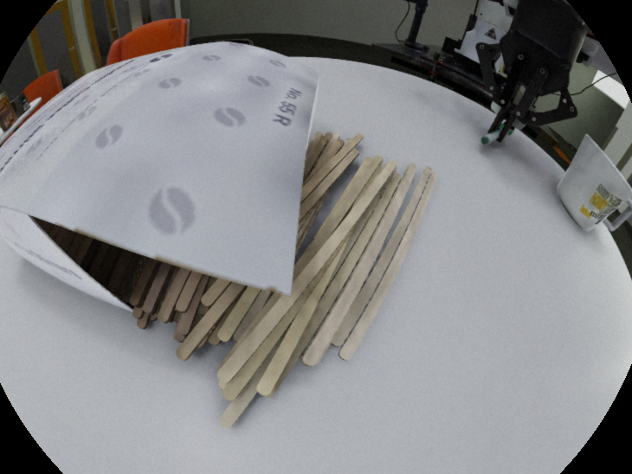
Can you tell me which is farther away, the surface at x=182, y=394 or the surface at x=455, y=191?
The surface at x=455, y=191.
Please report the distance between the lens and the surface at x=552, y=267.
12.0cm.
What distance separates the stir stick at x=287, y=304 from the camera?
8.1cm.
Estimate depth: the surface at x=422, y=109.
23.3cm.
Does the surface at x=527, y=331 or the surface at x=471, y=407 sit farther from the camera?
The surface at x=527, y=331.
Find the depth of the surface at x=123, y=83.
6.5cm.
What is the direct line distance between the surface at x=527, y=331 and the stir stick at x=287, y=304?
13.6cm.
